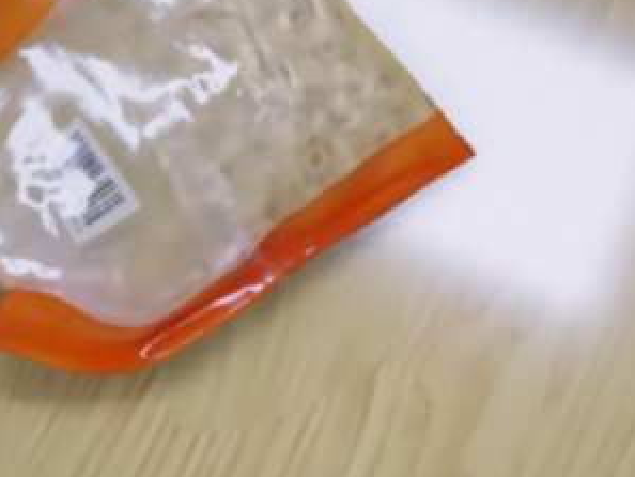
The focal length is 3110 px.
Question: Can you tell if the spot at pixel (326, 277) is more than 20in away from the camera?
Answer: Yep

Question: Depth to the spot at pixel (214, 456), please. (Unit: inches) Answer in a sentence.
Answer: From the lens, the spot at pixel (214, 456) is about 40.9in away.

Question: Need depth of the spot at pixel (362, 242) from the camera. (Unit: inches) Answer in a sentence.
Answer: The z-distance from the camera to the spot at pixel (362, 242) is 41.3in.

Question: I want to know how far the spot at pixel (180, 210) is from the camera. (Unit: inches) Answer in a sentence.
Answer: The spot at pixel (180, 210) lies at roughly 39.7in from the camera.

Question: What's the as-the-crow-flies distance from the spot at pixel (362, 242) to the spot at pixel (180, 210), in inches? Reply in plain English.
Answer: Straight-line distance, the spot at pixel (362, 242) to the spot at pixel (180, 210): 2.9in.

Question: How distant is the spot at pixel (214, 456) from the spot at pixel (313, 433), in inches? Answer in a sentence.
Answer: A string stretched from the spot at pixel (313, 433) to the spot at pixel (214, 456) would measure 1.3in.

